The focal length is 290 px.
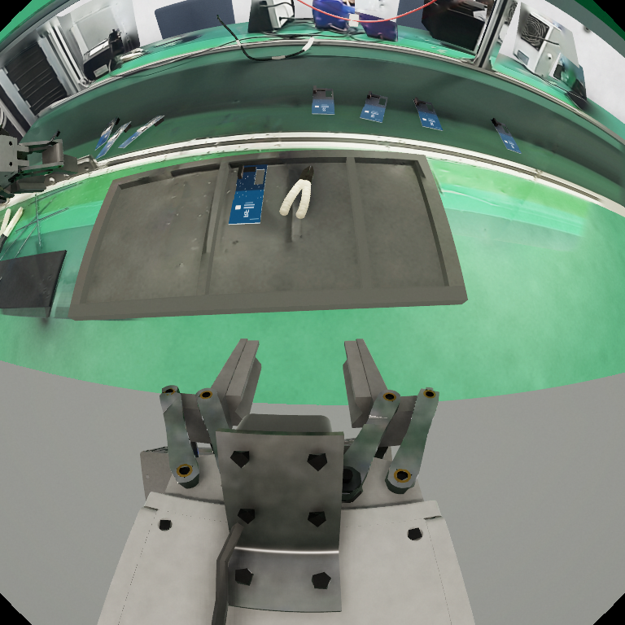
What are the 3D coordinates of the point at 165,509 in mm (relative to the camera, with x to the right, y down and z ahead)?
(-43, 58, 64)

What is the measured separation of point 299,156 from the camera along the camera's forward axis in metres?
0.337

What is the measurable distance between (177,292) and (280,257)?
0.117 metres

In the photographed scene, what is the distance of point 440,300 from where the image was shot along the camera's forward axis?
27.3 cm

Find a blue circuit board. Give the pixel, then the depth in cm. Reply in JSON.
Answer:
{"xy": [241, 207], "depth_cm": 31.8}

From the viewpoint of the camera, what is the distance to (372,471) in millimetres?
89

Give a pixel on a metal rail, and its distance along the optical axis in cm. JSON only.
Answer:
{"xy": [181, 146], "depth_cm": 37.0}

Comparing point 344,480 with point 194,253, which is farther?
point 194,253

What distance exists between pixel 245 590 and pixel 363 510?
3.9cm

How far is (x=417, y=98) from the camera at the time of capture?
1.331 ft

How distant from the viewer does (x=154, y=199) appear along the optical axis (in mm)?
331

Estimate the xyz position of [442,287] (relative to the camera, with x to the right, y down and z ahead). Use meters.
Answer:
(0.134, -0.026, 0.278)

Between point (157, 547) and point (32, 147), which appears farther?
point (32, 147)

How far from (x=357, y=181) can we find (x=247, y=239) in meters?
0.148

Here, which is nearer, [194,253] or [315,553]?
[315,553]

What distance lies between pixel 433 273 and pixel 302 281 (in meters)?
0.142

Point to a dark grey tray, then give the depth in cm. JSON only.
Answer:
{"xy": [382, 212], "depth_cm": 32.0}

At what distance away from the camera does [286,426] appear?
0.064 metres

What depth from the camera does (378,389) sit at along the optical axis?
5.27 inches

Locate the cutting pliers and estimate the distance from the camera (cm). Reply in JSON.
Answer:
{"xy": [283, 210], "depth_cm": 30.8}

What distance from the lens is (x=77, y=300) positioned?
27.2 cm
